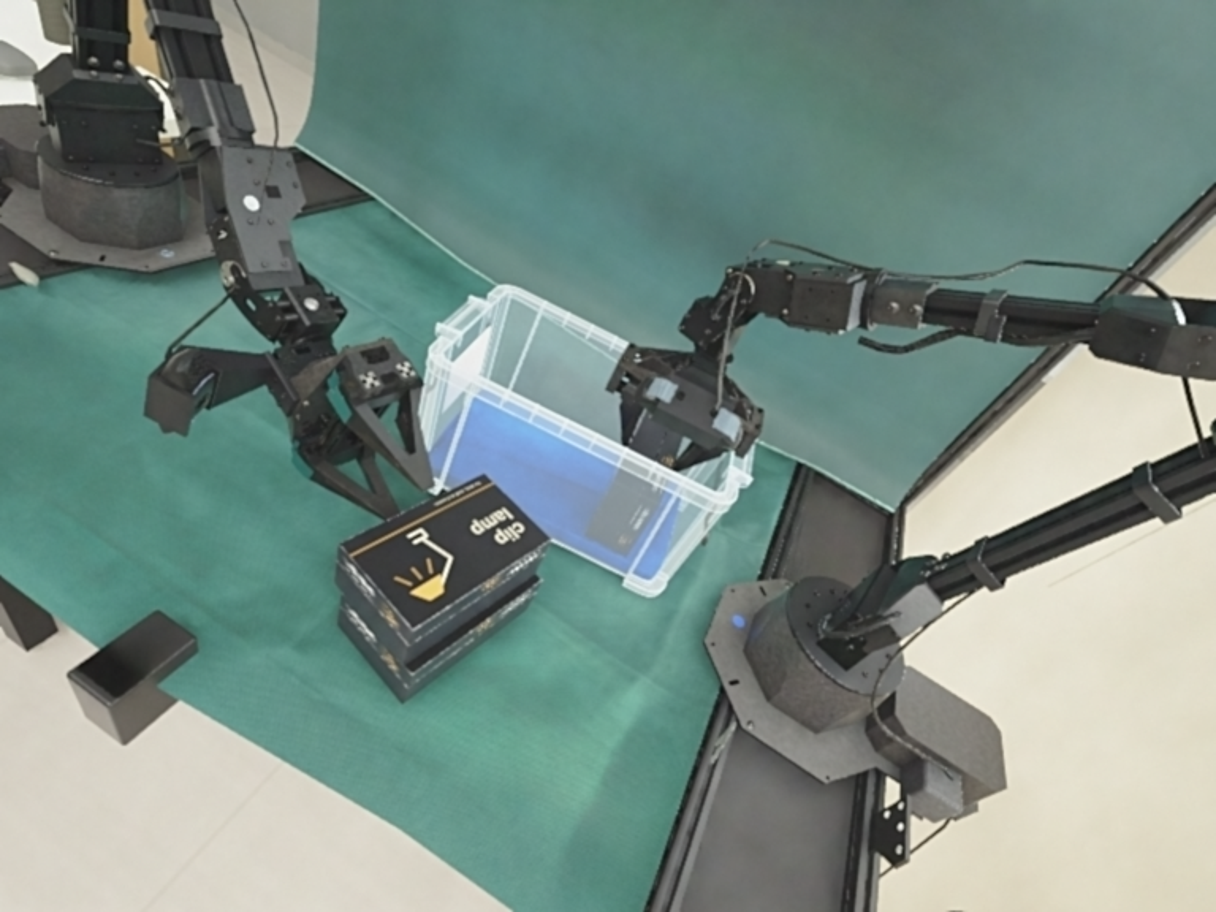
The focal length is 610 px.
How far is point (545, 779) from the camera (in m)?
0.478
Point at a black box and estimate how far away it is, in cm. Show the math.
Pixel: (421, 577)
Opposite edges: (359, 612), (515, 504)
Size in pixels = sqrt((515 - 359)^2 + (612 - 504)^2) = 190 px
True size ≈ 14.8 cm
Depth = focal length * true size / size in pixels = 610 * 14.8 / 190 = 47.5 cm
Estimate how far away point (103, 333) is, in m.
0.627
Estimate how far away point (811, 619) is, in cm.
56.1
